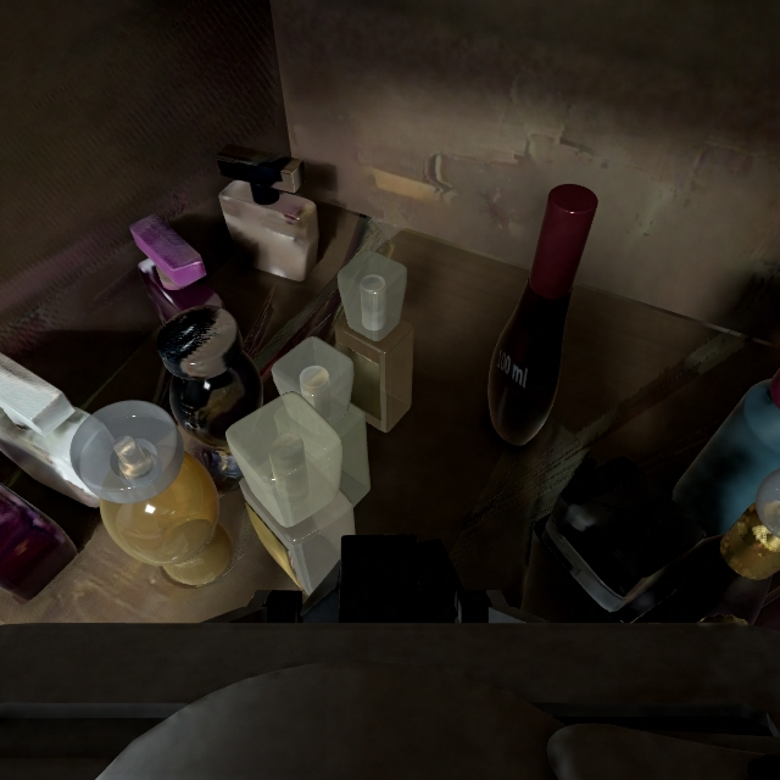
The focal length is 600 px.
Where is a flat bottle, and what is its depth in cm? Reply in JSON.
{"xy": [250, 213], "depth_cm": 49.0}
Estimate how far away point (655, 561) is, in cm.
22.4
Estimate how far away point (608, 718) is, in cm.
11.1
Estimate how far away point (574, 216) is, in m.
0.277
